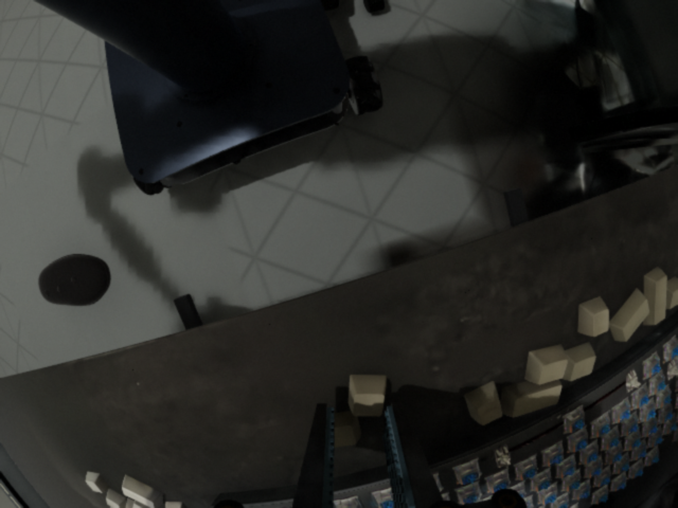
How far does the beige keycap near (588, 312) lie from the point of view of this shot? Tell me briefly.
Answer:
Close to 14.3 centimetres.
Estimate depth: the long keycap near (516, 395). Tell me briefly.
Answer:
Looks like 14.9 centimetres.
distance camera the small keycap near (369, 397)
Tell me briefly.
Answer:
14.5 centimetres from the camera.
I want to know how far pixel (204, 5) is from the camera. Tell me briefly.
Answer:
31.6 centimetres, roughly.
